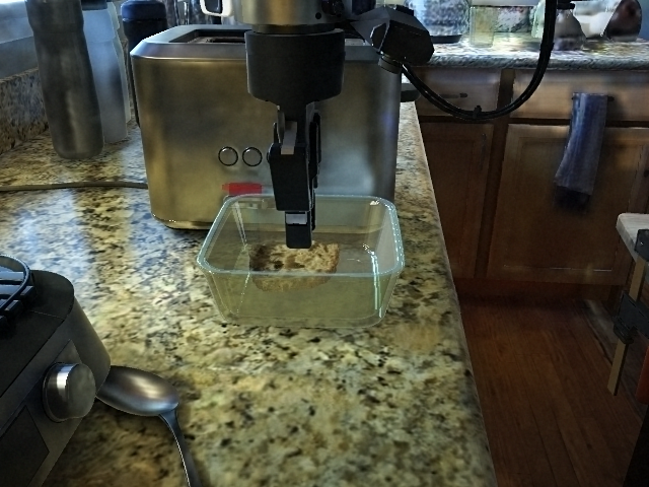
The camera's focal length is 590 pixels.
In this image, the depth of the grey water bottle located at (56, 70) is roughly 31 in.
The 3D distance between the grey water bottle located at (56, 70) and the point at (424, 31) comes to 23 in.
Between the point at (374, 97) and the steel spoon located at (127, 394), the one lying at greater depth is the point at (374, 97).
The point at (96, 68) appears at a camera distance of 35 in.
